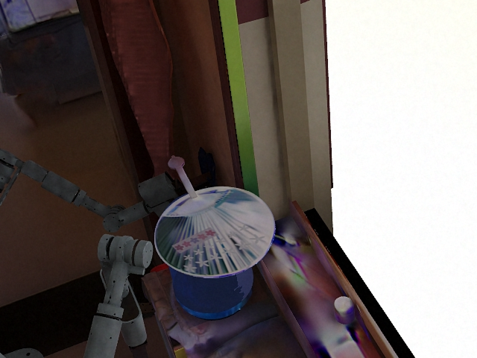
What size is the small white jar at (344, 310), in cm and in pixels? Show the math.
Physical size: about 6.0 cm
Opposite edges: (344, 296), (344, 324)
Apparent size = 324 - 296 = 28 px
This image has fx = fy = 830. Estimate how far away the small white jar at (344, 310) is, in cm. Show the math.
Distance from the camera = focal length * physical size / apparent size = 830 * 6.0 / 28 = 177.9 cm
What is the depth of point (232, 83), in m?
1.75
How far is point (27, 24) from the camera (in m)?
3.77
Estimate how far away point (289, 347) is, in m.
1.97
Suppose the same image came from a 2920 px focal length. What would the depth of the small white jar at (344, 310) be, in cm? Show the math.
Distance from the camera = focal length * physical size / apparent size = 2920 * 6.0 / 28 = 625.7 cm
